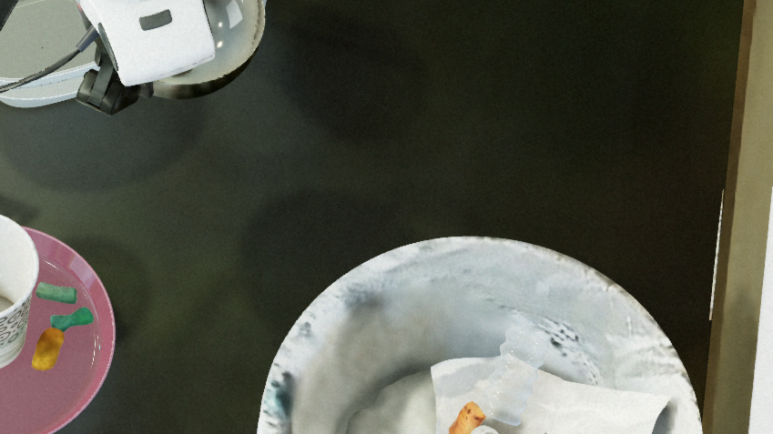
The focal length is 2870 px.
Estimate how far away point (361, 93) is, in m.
2.249
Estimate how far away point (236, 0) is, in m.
2.083
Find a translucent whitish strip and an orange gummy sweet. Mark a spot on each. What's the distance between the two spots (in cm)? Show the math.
Translucent whitish strip: pixel (522, 338), depth ≈ 187.2 cm
Orange gummy sweet: pixel (53, 345), depth ≈ 213.0 cm
Gap across the image ≈ 31.9 cm
Depth gap = 213.0 - 187.2 = 25.8 cm
Straight-line distance = √(gap across the image² + depth gap²) = √(31.9² + 25.8²) = 41.0 cm
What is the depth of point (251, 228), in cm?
218.9
